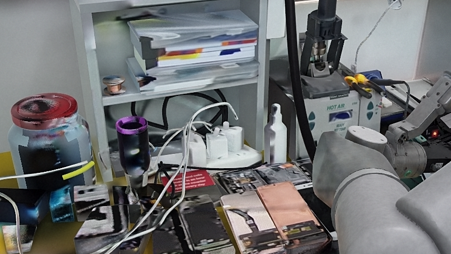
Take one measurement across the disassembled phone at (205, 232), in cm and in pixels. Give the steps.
Actual size ≈ 6.3 cm
Edge pixels: (190, 239), (224, 225)
Apparent size = √((224 - 190)² + (239 - 225)²) = 37 px
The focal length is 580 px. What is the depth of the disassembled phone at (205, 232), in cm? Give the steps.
Distance = focal length × actual size / apparent size = 580 × 6.3 / 37 = 98.8 cm
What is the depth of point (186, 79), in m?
1.065
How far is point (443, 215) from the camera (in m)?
0.493
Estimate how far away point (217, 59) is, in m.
1.076
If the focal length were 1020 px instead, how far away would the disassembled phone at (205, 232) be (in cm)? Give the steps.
Distance = focal length × actual size / apparent size = 1020 × 6.3 / 37 = 173.7 cm
